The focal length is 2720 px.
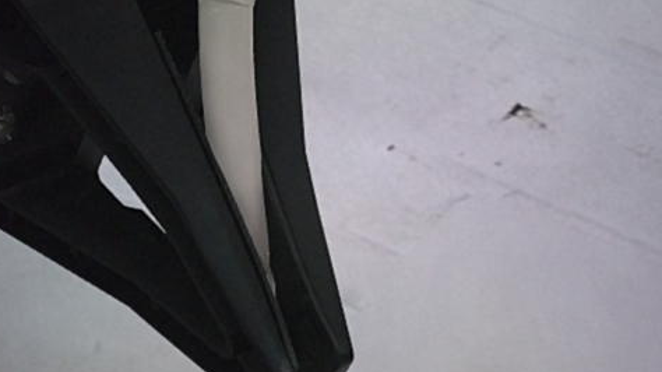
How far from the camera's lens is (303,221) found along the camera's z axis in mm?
446

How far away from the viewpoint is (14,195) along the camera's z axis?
1.552ft

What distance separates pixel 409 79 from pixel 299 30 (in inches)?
1.57

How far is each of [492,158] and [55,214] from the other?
342 millimetres

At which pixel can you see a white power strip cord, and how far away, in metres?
(242, 162), 0.441 metres

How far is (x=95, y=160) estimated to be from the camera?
472mm

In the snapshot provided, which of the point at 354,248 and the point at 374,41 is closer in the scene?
the point at 354,248

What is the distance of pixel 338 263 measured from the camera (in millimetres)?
762

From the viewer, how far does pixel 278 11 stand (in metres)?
0.45

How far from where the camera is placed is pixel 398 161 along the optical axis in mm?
795

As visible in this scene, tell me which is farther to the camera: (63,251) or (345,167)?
(345,167)

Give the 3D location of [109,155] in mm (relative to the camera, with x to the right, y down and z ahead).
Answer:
(-36, -5, 442)

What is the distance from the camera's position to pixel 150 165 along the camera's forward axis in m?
0.44

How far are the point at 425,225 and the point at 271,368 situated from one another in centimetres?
33.9

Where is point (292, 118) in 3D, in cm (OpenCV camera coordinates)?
(-0.6, -1.1, 44.8)

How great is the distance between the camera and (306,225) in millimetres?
446

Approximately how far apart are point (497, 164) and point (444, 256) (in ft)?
0.14

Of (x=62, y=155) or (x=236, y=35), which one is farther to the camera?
(x=62, y=155)
